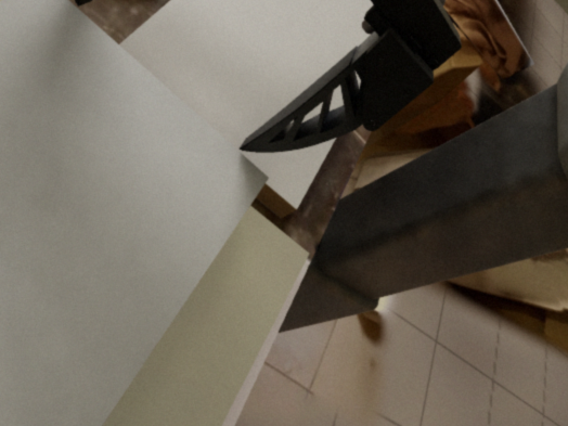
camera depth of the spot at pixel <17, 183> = 17.5 cm
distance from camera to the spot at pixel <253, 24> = 30.1 cm
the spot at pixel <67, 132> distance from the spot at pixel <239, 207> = 7.3 cm
